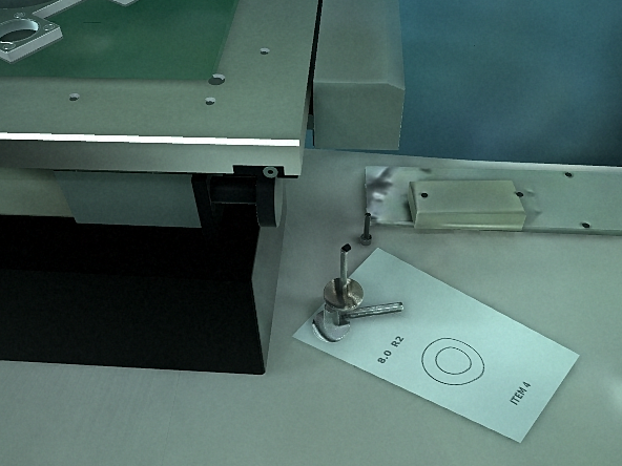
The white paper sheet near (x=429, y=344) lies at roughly 51.3 centimetres from the camera.
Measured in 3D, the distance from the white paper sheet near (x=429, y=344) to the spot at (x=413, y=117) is 84.1 centimetres.
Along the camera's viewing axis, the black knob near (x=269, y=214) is 38.3 centimetres out.
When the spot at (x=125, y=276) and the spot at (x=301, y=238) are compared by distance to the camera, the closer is the spot at (x=125, y=276).
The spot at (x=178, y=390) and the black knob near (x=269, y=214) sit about 19.9 centimetres from each other.
